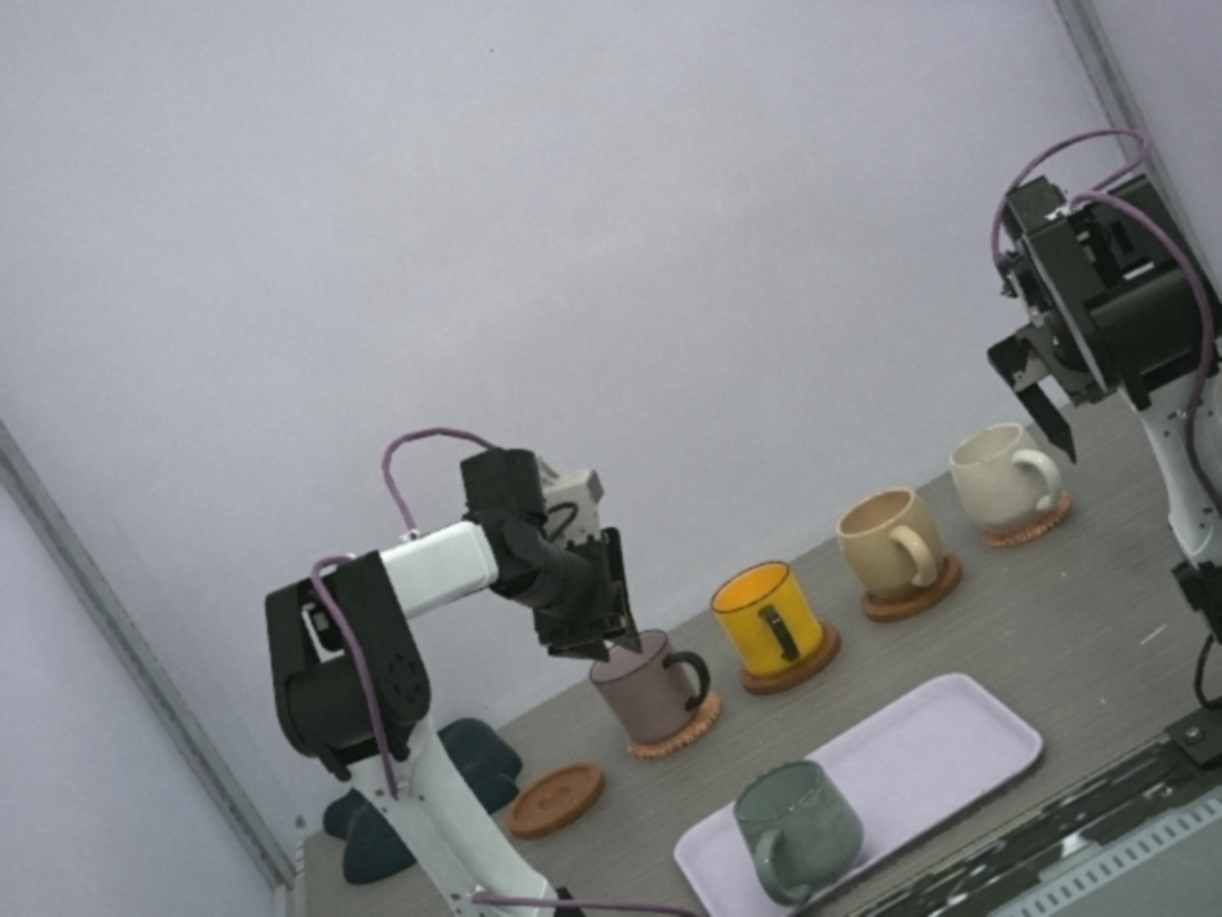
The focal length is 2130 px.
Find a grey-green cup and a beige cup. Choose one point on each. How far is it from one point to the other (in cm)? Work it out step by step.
Grey-green cup: at (804, 833), depth ≈ 168.2 cm
Beige cup: at (881, 533), depth ≈ 206.3 cm
Offset in the image plane ≈ 24.8 cm
Depth offset = 206.3 - 168.2 = 38.1 cm
Total distance = sqrt(offset in the image plane^2 + depth offset^2) = sqrt(24.8^2 + 38.1^2) = 45.5 cm
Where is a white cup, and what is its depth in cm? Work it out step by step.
Position in the image: (1009, 497)
Edge pixels: (981, 429), (1029, 525)
Apparent size = sqrt((1029 - 981)^2 + (525 - 429)^2) = 107 px
Real size ≈ 11.2 cm
Distance from the camera = focal length * real size / apparent size = 2130 * 11.2 / 107 = 223.0 cm
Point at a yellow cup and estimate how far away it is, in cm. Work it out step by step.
Position in the image: (778, 633)
Edge pixels: (730, 639), (805, 600)
Apparent size = sqrt((805 - 730)^2 + (639 - 600)^2) = 85 px
Real size ≈ 8.3 cm
Distance from the camera = focal length * real size / apparent size = 2130 * 8.3 / 85 = 208.0 cm
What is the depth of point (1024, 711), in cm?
181.4
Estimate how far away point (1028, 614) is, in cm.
196.5
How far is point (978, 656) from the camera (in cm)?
194.1
